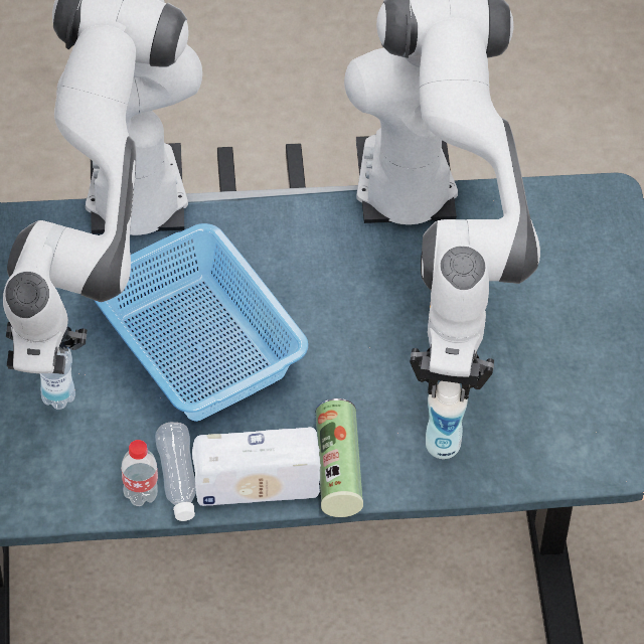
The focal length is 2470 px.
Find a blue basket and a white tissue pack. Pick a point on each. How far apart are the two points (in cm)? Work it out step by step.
Blue basket: pixel (203, 240), depth ~ 440.8 cm
White tissue pack: pixel (219, 480), depth ~ 410.2 cm
Gap in the image plane ~ 41.0 cm
Depth gap = 440.8 - 410.2 = 30.6 cm
Straight-line distance = sqrt(gap in the image plane**2 + depth gap**2) = sqrt(41.0**2 + 30.6**2) = 51.2 cm
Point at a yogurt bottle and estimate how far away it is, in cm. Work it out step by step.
Pixel: (440, 443)
Edge pixels: (427, 425), (461, 430)
Apparent size = sqrt((461 - 427)**2 + (430 - 425)**2) = 34 px
Real size ~ 5.6 cm
Depth = focal length * real size / apparent size = 2470 * 5.6 / 34 = 406.8 cm
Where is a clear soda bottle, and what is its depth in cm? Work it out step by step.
Pixel: (146, 484)
Edge pixels: (122, 478), (157, 478)
Apparent size = 157 - 122 = 35 px
Real size ~ 6.0 cm
Depth = focal length * real size / apparent size = 2470 * 6.0 / 35 = 423.4 cm
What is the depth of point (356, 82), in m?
4.251
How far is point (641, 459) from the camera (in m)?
4.242
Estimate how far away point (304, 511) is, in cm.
416.3
